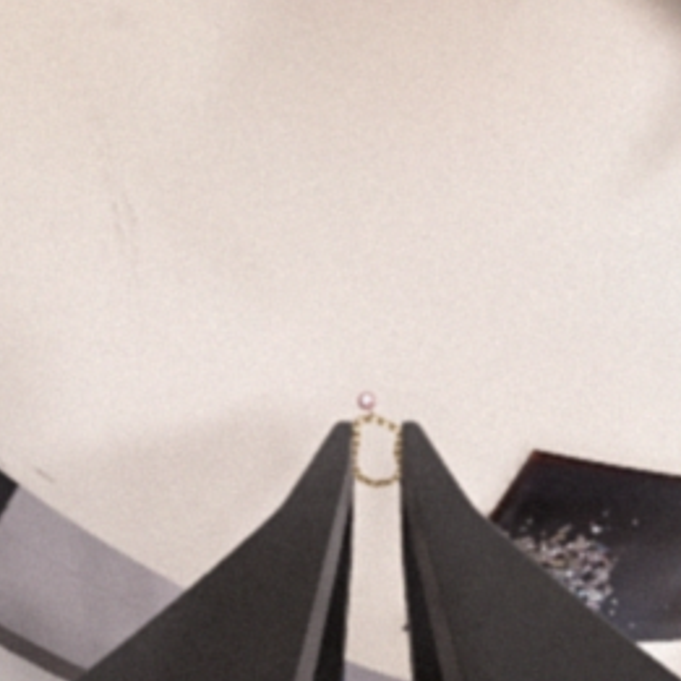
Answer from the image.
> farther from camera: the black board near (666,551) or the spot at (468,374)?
the black board near (666,551)
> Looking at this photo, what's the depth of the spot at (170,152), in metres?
around 0.111 metres
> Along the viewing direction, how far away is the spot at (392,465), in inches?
around 6.2 inches
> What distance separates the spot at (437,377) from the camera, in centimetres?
around 13.8 centimetres
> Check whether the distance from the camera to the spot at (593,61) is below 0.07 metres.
no
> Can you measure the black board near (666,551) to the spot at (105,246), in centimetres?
around 20.2 centimetres
